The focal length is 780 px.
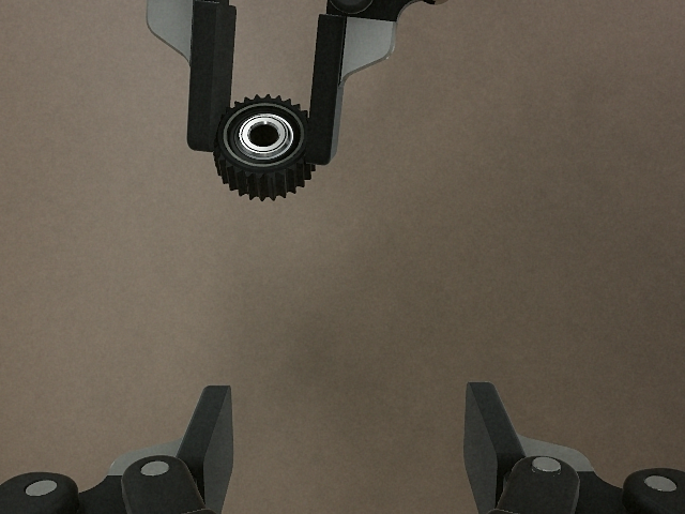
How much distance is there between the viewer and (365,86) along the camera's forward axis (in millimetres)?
331

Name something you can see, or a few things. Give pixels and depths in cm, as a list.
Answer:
- black bearing gear [258,137]: 21.4 cm

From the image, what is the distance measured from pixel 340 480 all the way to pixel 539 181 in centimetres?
14.1

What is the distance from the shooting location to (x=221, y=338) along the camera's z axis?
0.901 ft

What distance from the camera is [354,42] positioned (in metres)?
0.195

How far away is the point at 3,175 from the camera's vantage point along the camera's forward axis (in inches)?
12.05

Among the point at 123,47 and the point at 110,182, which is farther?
the point at 123,47

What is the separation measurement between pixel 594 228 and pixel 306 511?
0.151m

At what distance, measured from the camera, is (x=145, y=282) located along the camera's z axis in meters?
0.285

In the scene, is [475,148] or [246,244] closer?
[246,244]

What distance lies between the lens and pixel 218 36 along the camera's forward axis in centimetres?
19.8

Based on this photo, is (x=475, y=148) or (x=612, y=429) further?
(x=475, y=148)

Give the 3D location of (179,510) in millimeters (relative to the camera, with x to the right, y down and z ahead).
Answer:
(-27, 41, 127)

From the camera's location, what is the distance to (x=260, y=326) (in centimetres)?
27.7

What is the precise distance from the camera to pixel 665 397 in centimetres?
26.7

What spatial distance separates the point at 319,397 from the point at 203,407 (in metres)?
0.100

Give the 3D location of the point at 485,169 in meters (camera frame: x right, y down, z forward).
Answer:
(0.057, -0.035, 0.311)

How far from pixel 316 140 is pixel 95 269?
4.97 inches
